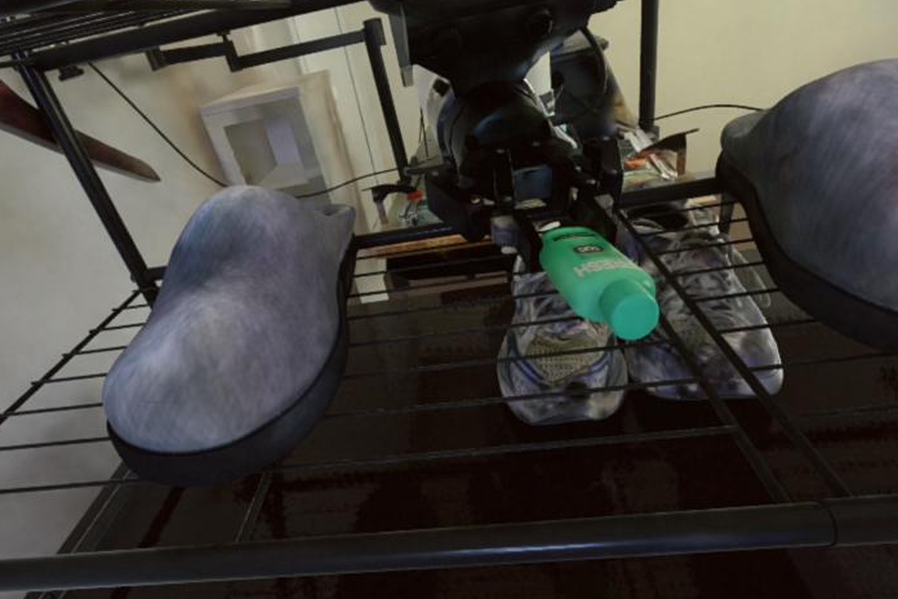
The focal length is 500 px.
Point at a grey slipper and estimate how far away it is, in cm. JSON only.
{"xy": [274, 333], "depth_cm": 21.4}
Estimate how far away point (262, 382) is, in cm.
20.2
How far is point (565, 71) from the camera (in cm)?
106.1
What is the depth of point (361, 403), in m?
0.47
